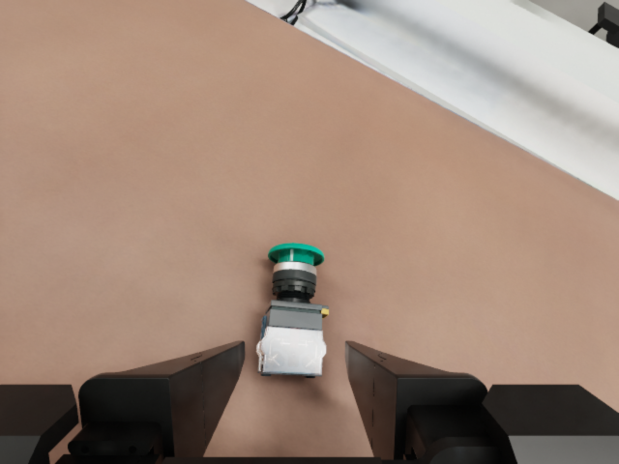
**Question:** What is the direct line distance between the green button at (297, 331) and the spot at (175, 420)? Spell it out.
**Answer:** Eighty-one millimetres

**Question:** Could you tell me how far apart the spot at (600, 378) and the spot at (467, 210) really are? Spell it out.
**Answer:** One hundred seventy-four millimetres

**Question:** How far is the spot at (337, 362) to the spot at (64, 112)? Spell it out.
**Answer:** Two hundred eighty-four millimetres

